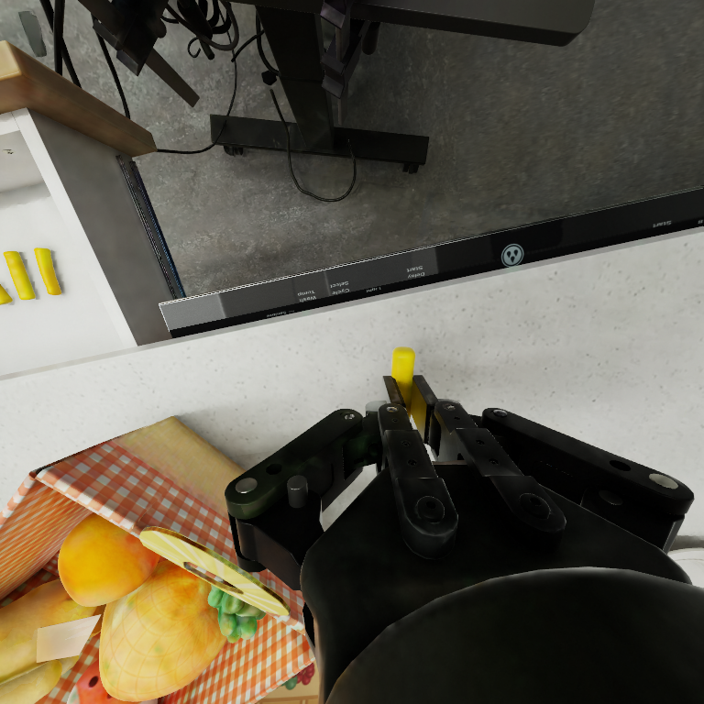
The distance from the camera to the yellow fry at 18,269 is 13.2 in.
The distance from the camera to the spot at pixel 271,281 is 10.3 in.
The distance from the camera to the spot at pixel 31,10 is 31.8 in.
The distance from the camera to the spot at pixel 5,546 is 6.2 in.
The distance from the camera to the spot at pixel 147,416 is 9.0 in.
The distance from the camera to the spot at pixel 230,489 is 3.2 in.
